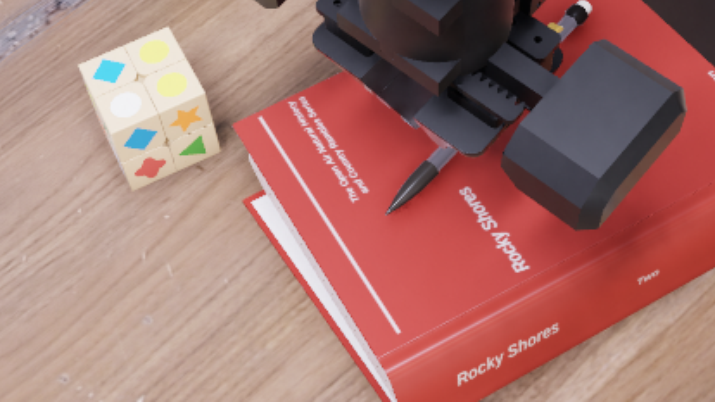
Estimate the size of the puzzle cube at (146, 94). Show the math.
Physical size ≈ 6.8 cm
Edge pixels: (124, 45), (179, 168)
Size in the image = √((179 − 124)² + (168 − 45)²) = 135 px
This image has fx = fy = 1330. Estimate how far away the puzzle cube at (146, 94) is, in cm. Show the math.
Distance = focal length × physical size / size in the image = 1330 × 6.8 / 135 = 67.0 cm
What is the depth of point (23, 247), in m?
0.650
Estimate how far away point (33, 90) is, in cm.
71.5
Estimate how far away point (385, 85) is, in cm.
53.6
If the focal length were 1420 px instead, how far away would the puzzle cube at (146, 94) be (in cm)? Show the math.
Distance = focal length × physical size / size in the image = 1420 × 6.8 / 135 = 71.5 cm
